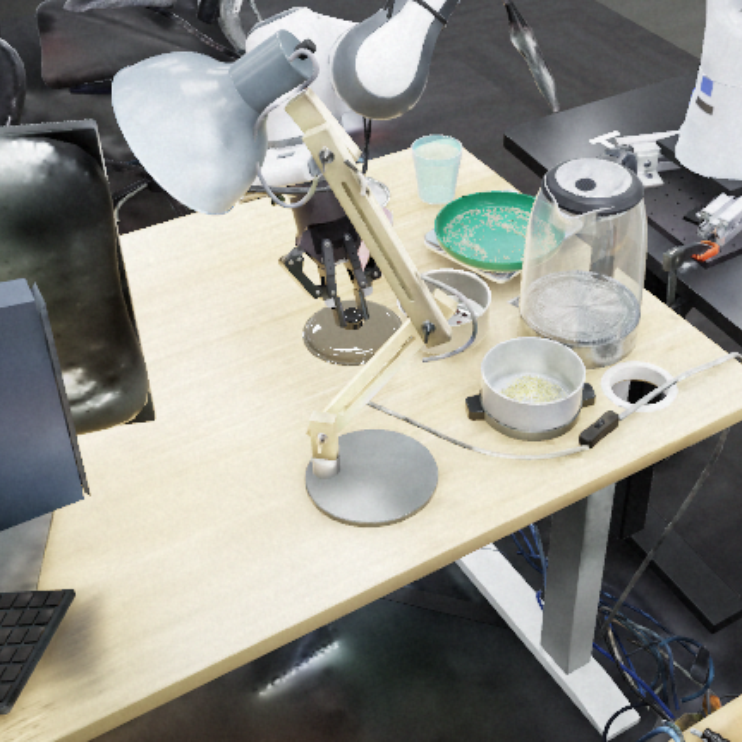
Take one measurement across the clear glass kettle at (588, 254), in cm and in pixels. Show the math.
Actual size ≈ 14.6 cm
Edge pixels: (525, 248), (645, 260)
Size in the image = sqrt((645 - 525)^2 + (260 - 248)^2) = 121 px
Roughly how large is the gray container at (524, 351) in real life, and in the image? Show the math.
Actual size ≈ 13.1 cm
Edge pixels: (481, 368), (582, 410)
Size in the image = sqrt((582 - 481)^2 + (410 - 368)^2) = 109 px
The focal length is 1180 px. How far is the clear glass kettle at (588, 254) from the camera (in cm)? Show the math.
Depth = focal length * actual size / size in the image = 1180 * 14.6 / 121 = 142.4 cm
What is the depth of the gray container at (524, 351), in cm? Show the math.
Depth = focal length * actual size / size in the image = 1180 * 13.1 / 109 = 141.8 cm
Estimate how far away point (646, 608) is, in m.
2.193
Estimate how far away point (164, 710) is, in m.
2.000
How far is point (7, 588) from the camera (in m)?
1.189
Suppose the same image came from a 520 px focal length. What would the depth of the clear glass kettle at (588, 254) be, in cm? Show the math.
Depth = focal length * actual size / size in the image = 520 * 14.6 / 121 = 62.7 cm
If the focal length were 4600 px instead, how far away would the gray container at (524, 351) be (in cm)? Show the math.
Depth = focal length * actual size / size in the image = 4600 * 13.1 / 109 = 552.8 cm
